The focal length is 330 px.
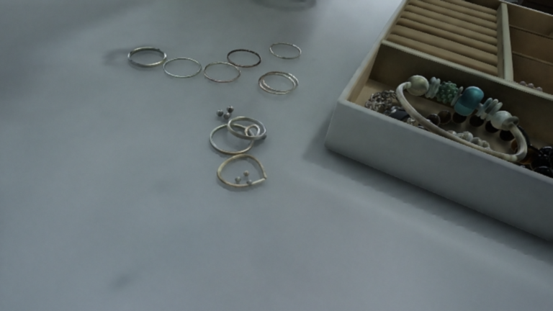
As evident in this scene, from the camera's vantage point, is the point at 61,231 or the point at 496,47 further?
the point at 496,47

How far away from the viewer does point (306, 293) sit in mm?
100

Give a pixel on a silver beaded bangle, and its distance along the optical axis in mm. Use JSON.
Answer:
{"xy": [415, 86], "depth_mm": 161}

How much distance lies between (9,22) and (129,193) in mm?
154

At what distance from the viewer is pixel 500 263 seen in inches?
4.60

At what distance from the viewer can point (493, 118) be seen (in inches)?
5.97

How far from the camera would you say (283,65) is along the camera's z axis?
0.640ft

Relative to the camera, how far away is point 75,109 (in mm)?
146

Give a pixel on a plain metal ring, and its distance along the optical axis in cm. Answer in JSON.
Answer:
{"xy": [157, 50], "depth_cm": 18.6}

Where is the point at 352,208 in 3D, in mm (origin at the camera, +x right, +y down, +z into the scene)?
(29, 20, 126)

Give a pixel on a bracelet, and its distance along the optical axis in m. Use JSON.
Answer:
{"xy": [438, 119], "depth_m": 0.157}

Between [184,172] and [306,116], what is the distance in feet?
0.218

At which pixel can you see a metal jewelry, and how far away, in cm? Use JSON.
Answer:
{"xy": [247, 131], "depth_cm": 14.2}

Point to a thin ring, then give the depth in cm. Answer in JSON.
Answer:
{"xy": [218, 173], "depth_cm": 12.7}

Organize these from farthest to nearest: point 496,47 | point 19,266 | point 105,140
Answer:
point 496,47 > point 105,140 > point 19,266

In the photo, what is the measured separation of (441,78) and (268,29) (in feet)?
0.382

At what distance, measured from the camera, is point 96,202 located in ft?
0.373

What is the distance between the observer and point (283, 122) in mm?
158

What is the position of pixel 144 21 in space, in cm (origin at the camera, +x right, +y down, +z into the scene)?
(-8.5, -8.6, 21.3)

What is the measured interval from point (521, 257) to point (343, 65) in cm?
13.4

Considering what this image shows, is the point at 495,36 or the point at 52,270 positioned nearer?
the point at 52,270

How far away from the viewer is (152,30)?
0.206 metres
